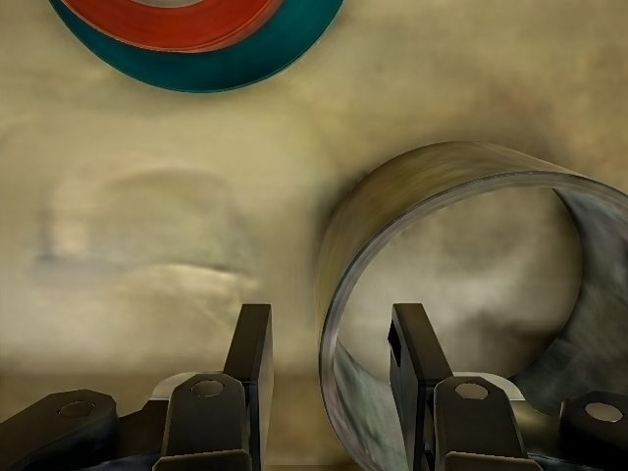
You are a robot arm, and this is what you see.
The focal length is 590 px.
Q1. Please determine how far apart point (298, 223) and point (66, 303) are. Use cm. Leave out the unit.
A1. 7.2

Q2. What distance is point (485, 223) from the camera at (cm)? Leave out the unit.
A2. 16.5

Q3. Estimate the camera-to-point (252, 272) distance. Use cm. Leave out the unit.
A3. 16.8

